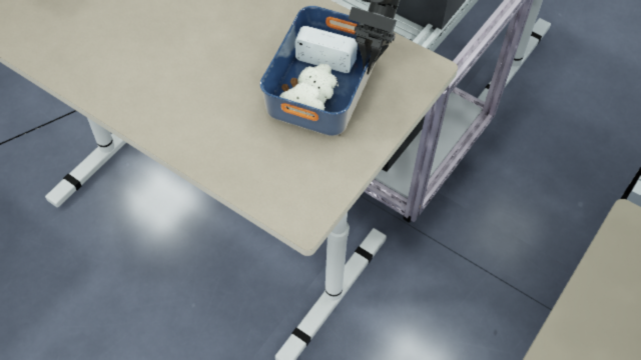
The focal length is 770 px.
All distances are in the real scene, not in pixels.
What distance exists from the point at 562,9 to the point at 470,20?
0.392m

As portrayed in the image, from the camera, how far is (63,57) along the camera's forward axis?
70.12 inches

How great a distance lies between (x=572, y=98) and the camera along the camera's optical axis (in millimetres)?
2907

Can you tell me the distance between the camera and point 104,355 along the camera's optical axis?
2.329 meters

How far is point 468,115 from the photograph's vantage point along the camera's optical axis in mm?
2657

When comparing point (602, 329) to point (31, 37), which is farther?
point (31, 37)

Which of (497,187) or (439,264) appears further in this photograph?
(497,187)

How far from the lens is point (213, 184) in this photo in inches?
62.86

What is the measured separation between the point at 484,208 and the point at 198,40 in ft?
4.107

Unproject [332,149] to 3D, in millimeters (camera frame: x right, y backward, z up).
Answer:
(25, -1650, 65)

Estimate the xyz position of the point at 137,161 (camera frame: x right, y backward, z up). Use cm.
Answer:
(-64.4, -271.9, 6.5)

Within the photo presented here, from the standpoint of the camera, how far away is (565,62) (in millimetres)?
3005

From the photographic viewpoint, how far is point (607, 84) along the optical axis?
2947 mm

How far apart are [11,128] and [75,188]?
395mm

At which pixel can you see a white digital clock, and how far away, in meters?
(310, 45), 1.719 meters

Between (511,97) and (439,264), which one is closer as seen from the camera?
(439,264)

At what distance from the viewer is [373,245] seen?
2502mm

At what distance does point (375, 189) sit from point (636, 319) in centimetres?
108.4
